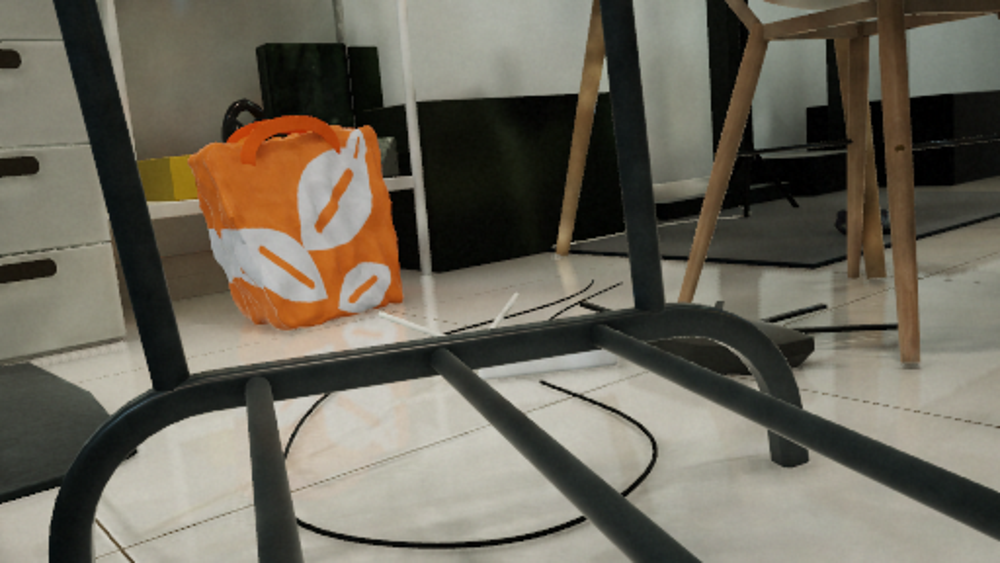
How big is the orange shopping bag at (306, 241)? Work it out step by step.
Physical span: about 35.6 cm
Edge pixels: (273, 119), (328, 320)
Apparent span = sqrt((328 - 273)^2 + (320 - 119)^2) = 208 px
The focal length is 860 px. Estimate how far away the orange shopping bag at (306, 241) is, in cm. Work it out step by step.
Distance from the camera = focal length * physical span / apparent span = 860 * 35.6 / 208 = 147.2 cm
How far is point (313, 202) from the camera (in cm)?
147.8
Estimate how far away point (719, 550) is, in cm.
54.9
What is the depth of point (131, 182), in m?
0.51
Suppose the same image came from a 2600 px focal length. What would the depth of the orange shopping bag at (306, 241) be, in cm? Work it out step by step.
Distance from the camera = focal length * physical span / apparent span = 2600 * 35.6 / 208 = 445.0 cm
